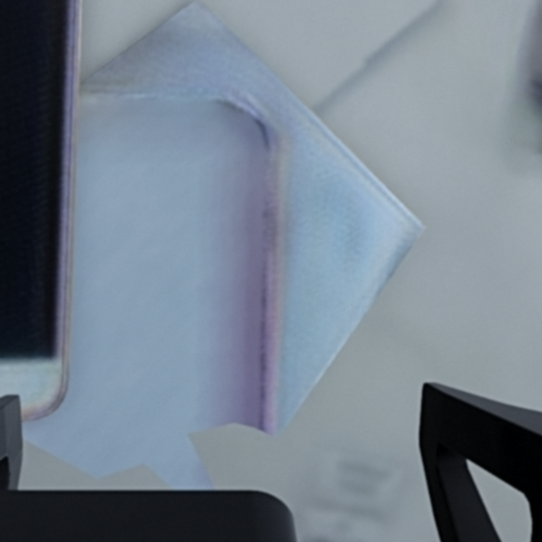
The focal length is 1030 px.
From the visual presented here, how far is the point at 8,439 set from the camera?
0.195m

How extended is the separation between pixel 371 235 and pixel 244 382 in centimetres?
6.3

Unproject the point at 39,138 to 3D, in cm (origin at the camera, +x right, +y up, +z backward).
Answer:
(-6.6, 3.8, -28.6)

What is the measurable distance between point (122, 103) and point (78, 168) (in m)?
0.023

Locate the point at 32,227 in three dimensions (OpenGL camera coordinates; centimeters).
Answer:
(-6.8, 1.3, -29.0)

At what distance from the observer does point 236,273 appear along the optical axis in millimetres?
325

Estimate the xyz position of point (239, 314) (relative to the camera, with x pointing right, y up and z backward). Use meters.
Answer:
(-0.010, -0.014, -0.328)

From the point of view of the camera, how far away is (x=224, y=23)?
1.011 ft

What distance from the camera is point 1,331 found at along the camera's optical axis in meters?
0.292

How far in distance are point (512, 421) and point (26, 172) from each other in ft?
0.561

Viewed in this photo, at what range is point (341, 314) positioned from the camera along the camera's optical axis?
1.121ft

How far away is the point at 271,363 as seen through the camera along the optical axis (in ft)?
1.102

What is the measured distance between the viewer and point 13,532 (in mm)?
126

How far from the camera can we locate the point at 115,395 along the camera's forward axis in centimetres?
31.8

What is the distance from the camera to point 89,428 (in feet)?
1.041
